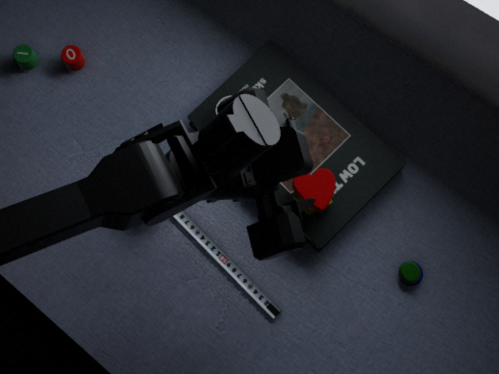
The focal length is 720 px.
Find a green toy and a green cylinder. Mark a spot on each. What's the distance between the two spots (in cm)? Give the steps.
Green toy: pixel (413, 272), depth ≈ 92.5 cm
Green cylinder: pixel (22, 59), depth ≈ 100.9 cm
Difference across the image ≈ 59.5 cm
Depth difference = 100.9 - 92.5 = 8.4 cm
Total distance = √(difference across the image² + depth difference²) = √(59.5² + 8.4²) = 60.1 cm
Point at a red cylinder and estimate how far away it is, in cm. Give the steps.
Position in the image: (74, 59)
Edges: (66, 46), (78, 70)
Apparent size = √((78 - 66)² + (70 - 46)²) = 27 px
Physical size ≈ 3.8 cm
Distance = focal length × physical size / apparent size = 720 × 3.8 / 27 = 101.3 cm
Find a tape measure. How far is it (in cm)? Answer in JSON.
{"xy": [204, 238], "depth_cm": 95.7}
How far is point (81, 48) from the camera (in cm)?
104.3
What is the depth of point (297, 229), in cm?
77.0
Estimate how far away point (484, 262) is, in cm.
94.2
